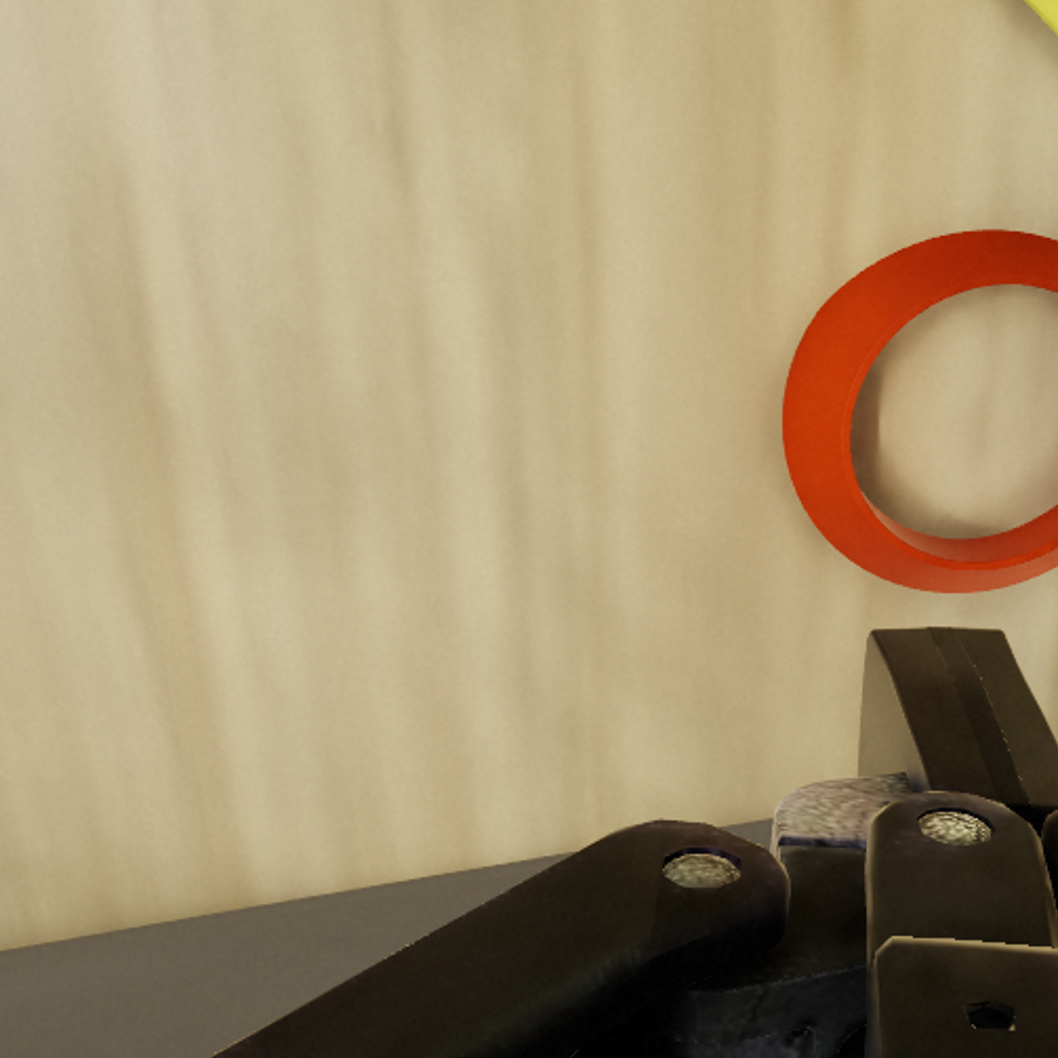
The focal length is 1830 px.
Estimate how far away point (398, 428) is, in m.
0.21
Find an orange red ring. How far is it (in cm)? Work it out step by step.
Pixel: (979, 562)
Opposite edges: (974, 231), (974, 592)
Size in the image = 592 - 231 = 361 px
Physical size ~ 4.2 cm
Depth = focal length * physical size / size in the image = 1830 * 4.2 / 361 = 21.3 cm
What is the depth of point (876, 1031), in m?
0.10
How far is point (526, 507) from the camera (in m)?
0.22
